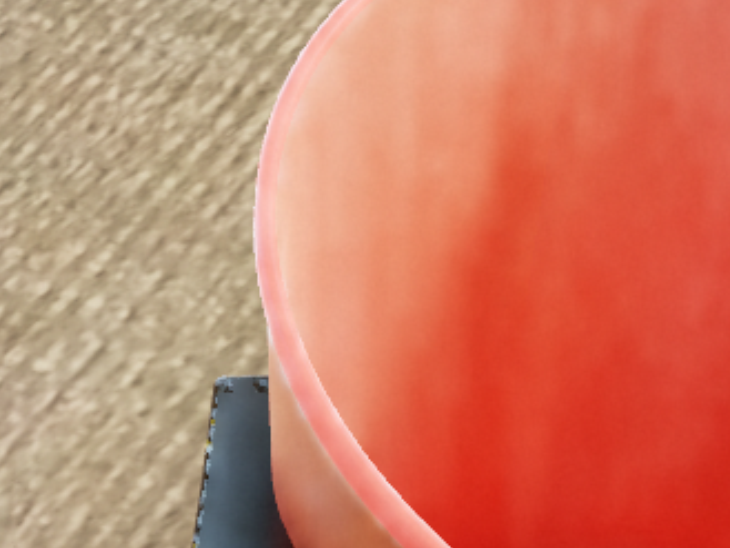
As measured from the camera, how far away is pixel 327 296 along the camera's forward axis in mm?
151

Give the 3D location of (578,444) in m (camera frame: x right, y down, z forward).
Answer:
(0.021, 0.017, 0.193)

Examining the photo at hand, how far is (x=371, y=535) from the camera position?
0.375 feet

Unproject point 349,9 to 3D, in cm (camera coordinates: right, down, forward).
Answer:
(-0.1, -1.8, 13.7)

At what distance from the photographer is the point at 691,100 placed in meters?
0.166

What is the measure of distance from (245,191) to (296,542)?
121 mm

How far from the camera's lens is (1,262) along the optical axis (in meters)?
0.243

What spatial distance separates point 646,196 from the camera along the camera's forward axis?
173 millimetres

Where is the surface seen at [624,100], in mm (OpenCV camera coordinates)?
(21, -14, 165)

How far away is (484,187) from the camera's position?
0.541 ft

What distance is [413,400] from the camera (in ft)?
0.578

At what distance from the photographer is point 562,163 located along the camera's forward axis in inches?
6.61

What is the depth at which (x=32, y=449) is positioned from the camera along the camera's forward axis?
22.1 centimetres
